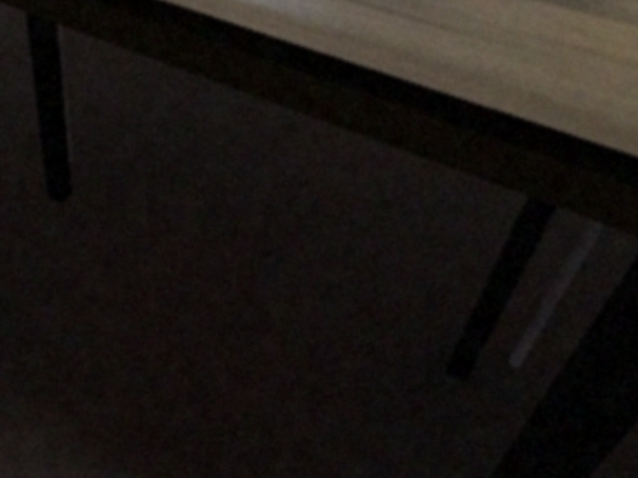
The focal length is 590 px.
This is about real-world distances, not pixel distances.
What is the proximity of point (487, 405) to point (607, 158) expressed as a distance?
879 millimetres

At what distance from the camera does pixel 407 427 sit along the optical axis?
0.991 m

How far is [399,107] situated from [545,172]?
0.063 m

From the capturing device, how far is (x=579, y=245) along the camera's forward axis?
3.063 ft

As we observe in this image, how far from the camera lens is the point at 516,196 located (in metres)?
1.535

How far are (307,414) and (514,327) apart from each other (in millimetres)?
464

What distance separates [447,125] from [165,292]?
0.928m

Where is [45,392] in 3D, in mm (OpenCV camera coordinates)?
(-420, 228, 911)

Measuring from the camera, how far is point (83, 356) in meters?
0.967

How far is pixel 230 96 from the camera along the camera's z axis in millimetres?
1666

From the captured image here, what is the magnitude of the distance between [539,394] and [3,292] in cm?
95.1

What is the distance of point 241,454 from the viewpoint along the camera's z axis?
0.904 m

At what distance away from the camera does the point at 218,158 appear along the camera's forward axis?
1431 millimetres

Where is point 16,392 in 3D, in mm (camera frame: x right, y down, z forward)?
(-461, 227, 902)

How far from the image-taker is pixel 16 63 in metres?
1.602

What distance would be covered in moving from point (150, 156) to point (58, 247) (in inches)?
13.95

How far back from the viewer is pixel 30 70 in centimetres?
158.8

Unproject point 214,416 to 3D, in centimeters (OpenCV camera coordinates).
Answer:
(-16.4, 26.5, 93.8)
